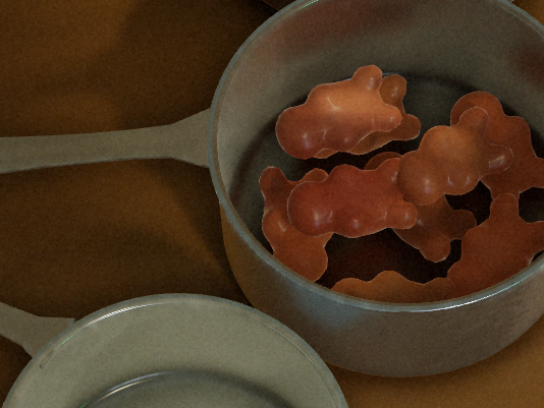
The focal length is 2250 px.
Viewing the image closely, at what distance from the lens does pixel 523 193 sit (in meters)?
0.433

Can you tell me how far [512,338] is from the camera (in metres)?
0.414

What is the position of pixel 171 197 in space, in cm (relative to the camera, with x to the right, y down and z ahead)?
(-1.9, -0.1, 43.6)

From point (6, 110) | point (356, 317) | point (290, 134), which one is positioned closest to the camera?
point (356, 317)

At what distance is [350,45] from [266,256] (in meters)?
0.062

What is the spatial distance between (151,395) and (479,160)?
2.94 inches

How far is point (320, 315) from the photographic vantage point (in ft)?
1.308

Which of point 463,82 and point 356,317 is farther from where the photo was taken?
point 463,82

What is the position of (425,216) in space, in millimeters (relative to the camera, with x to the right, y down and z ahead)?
(29, 2, 420)

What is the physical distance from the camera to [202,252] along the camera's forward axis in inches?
16.92

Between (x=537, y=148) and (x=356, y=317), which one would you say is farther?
(x=537, y=148)

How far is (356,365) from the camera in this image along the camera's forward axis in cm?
41.1

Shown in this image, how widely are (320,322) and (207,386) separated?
28 millimetres

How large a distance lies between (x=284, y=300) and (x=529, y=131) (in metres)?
0.062

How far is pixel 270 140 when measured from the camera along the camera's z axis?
44.0cm

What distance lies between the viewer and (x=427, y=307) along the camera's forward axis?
0.386 m

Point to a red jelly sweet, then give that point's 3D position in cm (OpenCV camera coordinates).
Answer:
[470,151], at (3.7, -1.0, 41.8)

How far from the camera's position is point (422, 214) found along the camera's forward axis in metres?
0.420
